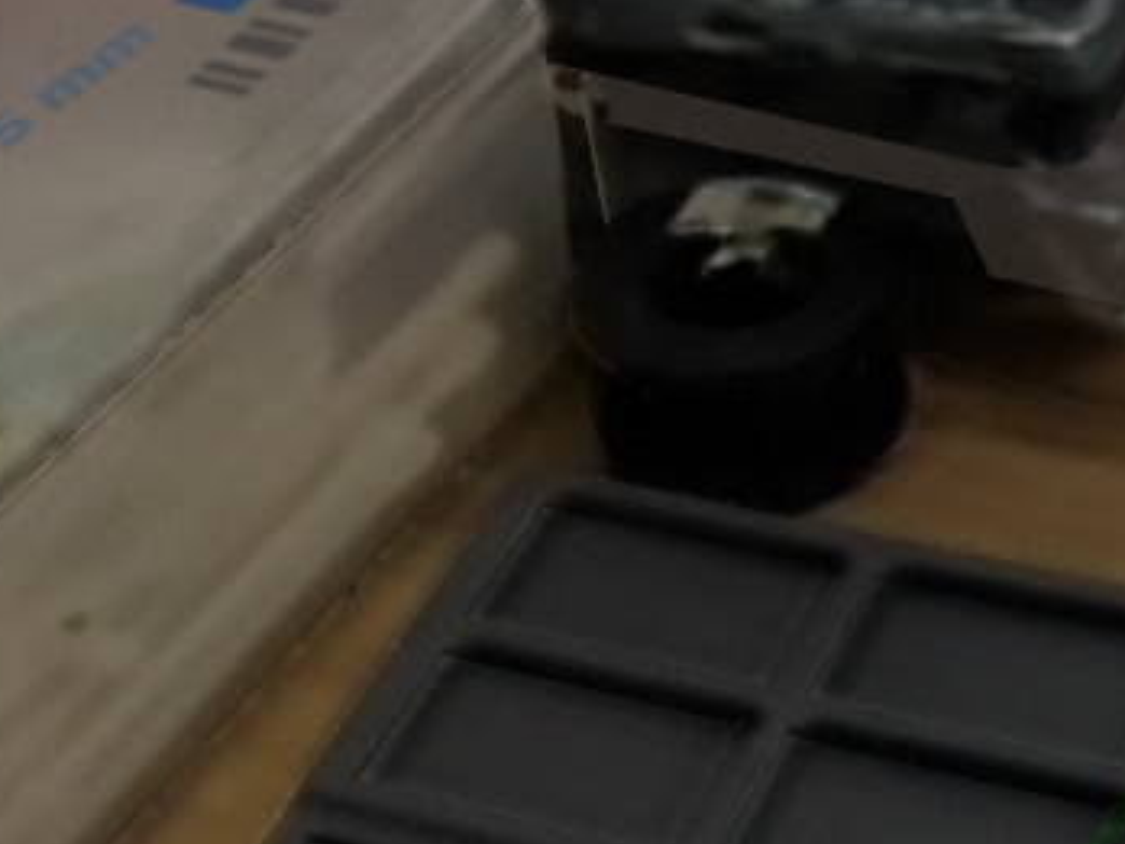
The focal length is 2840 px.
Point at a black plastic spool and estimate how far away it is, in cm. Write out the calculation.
Pixel: (748, 315)
Edge pixels: (585, 349), (901, 319)
Apparent size = sqrt((901 - 585)^2 + (349 - 319)^2) = 317 px
True size: about 2.9 cm
Depth = focal length * true size / apparent size = 2840 * 2.9 / 317 = 26.0 cm
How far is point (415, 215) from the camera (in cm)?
25.7
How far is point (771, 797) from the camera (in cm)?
24.0
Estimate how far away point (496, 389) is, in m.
0.278
